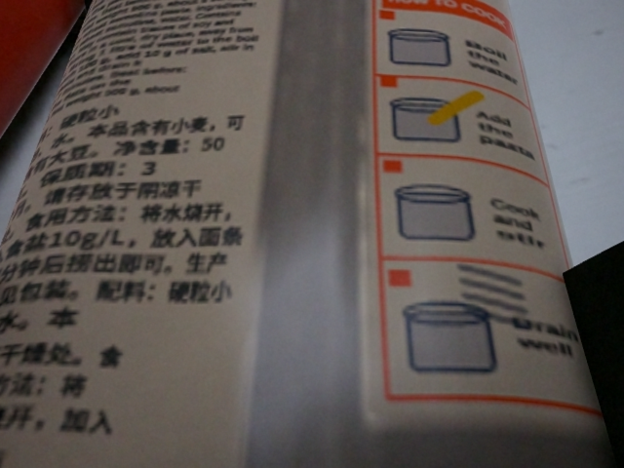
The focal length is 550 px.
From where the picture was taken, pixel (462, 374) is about 5.5 cm away.
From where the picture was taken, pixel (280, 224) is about 6.3 cm away.
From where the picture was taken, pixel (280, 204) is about 6.4 cm away.
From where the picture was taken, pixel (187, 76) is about 7.7 cm away.
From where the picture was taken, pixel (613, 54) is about 18.9 cm away.
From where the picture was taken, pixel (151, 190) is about 6.8 cm away.
